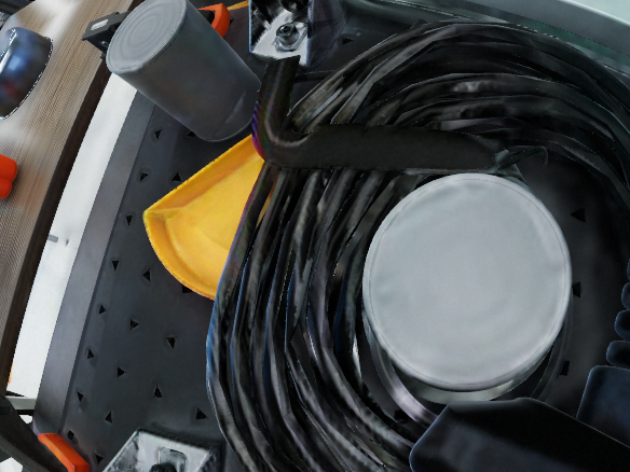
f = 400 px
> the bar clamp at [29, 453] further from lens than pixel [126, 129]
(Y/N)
N.
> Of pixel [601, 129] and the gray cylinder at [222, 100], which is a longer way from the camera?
The gray cylinder at [222, 100].
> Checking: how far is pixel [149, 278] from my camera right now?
18.3 cm.
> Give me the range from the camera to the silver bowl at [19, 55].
29.8 cm.
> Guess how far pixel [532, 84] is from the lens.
10.1 cm.
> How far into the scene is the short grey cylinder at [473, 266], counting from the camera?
7.3 cm.
